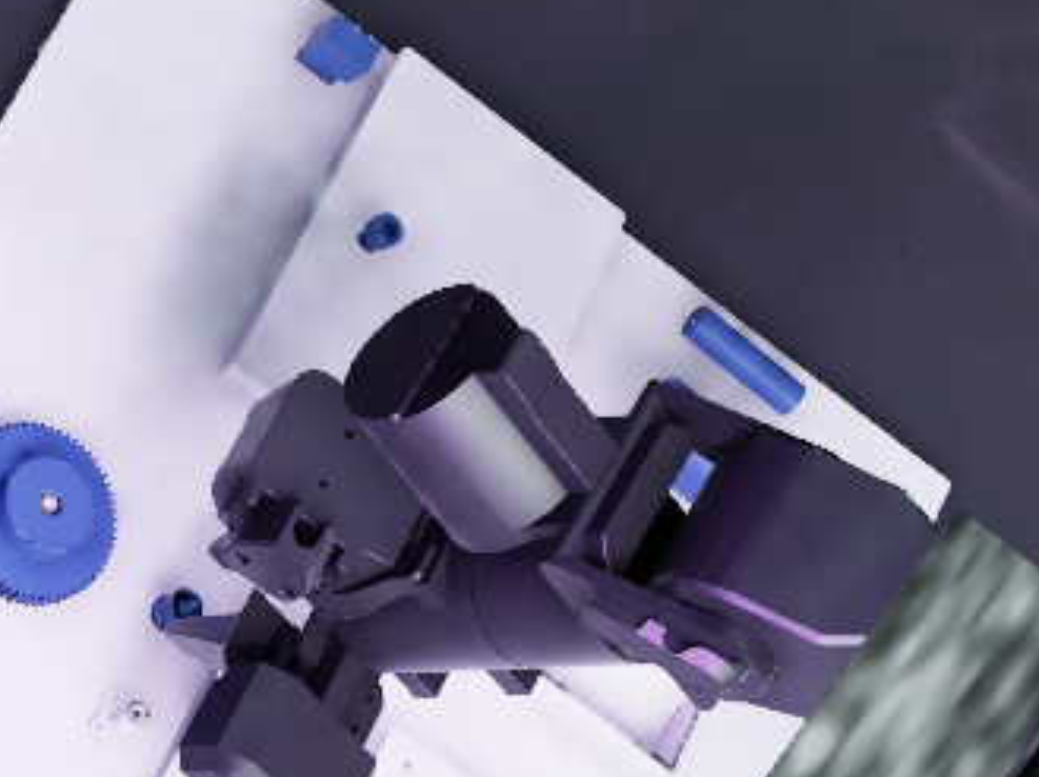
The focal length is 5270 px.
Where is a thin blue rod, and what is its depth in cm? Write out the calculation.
Position in the image: (765, 383)
Edges: (688, 316), (798, 405)
Size in pixels = sqrt((798 - 688)^2 + (405 - 316)^2) = 141 px
True size ≈ 5.2 cm
Depth = focal length * true size / size in pixels = 5270 * 5.2 / 141 = 194.4 cm
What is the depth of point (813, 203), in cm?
199.2
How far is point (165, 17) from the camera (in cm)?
188.7
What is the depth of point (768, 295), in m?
1.968
